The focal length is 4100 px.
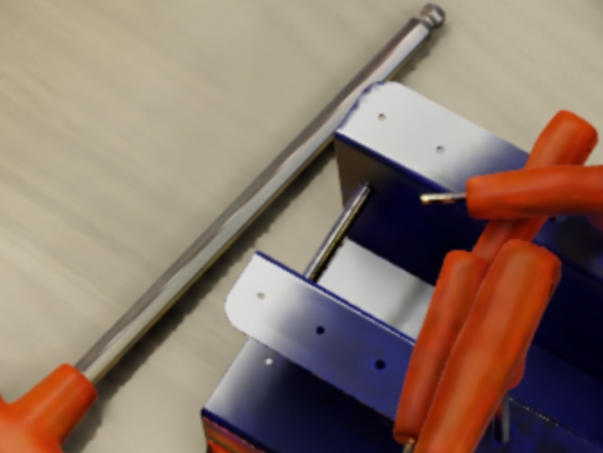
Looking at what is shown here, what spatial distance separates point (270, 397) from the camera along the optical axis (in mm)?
1269

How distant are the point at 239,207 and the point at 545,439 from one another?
0.522 ft

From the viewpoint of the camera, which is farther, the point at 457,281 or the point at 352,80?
the point at 352,80

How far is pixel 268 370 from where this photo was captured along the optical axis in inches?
50.08

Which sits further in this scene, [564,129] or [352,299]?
[352,299]

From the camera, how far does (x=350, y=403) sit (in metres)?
1.267

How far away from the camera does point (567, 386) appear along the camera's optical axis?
4.256ft

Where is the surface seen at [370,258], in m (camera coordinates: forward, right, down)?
(1.319, 0.022, 0.010)

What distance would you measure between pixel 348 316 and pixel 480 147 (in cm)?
6.7

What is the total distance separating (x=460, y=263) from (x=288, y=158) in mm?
168

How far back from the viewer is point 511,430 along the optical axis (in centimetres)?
120.9

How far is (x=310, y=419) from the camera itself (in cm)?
126.5

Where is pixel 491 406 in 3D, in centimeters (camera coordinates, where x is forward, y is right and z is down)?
(113.4, 5.3, 5.0)

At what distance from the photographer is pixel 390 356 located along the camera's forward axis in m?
1.220

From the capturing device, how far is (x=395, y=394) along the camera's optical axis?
1216 millimetres

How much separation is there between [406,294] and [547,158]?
0.426 ft

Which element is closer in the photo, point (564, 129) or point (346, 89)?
point (564, 129)
